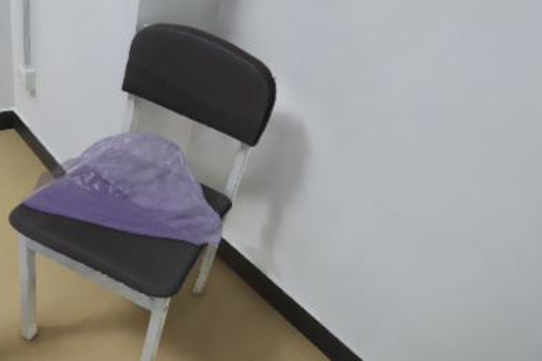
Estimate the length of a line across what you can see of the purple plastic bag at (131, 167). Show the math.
Real size ≈ 23.4 cm
Opposite edges: (118, 230), (140, 131)
Size in the image = sqrt((140 - 118)^2 + (230 - 131)^2) = 101 px
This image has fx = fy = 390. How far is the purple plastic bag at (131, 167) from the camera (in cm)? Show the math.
Distance from the camera = focal length * real size / size in the image = 390 * 23.4 / 101 = 90.4 cm
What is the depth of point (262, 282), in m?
1.315
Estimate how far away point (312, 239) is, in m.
1.151
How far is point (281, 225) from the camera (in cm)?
121.4
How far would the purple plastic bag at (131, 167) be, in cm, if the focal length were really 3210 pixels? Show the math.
Distance from the camera = focal length * real size / size in the image = 3210 * 23.4 / 101 = 743.7 cm
